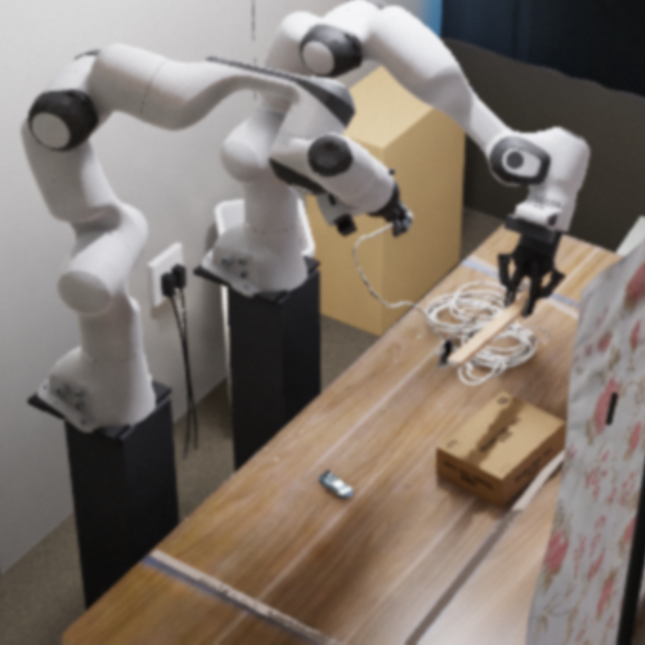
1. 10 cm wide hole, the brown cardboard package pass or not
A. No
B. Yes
A. No
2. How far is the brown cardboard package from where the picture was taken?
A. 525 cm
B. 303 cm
B. 303 cm
